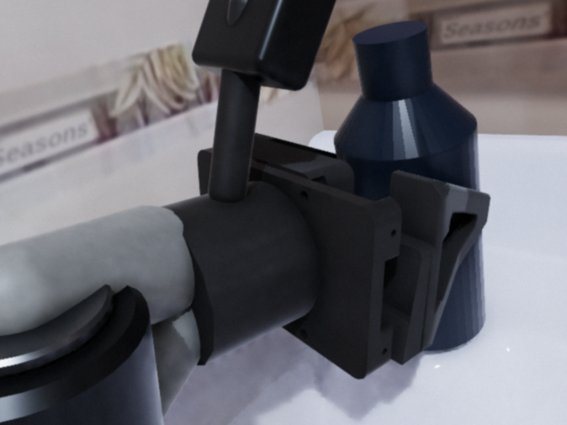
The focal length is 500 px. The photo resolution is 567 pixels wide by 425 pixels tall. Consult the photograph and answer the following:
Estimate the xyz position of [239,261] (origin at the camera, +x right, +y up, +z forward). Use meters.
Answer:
(-0.014, -0.015, 0.159)

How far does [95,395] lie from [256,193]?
0.098 meters

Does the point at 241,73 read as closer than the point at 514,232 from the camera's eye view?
Yes

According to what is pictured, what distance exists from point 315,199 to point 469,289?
0.405 ft

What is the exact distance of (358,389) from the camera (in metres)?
0.293

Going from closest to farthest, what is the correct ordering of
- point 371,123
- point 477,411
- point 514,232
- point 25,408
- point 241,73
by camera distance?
point 25,408 → point 241,73 → point 371,123 → point 477,411 → point 514,232

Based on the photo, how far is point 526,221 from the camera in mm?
339

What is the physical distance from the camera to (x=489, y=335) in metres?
0.283

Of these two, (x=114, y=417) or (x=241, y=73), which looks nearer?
(x=114, y=417)

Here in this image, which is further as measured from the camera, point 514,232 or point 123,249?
point 514,232

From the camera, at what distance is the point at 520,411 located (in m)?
0.271

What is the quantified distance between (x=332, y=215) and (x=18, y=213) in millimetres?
181

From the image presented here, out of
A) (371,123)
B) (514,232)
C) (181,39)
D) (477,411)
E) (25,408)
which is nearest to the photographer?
(25,408)

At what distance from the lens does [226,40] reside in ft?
0.522

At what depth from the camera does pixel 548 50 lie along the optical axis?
0.316 metres

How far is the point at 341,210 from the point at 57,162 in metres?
0.180

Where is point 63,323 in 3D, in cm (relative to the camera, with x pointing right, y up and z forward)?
(-4.7, -2.4, 10.4)

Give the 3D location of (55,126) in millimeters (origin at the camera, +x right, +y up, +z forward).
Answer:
(-125, 47, 265)

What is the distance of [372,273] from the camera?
0.160m

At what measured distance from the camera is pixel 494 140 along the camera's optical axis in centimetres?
34.7

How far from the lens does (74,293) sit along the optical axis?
110 mm

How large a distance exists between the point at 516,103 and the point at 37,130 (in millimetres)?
295

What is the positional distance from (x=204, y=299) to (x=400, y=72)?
121mm
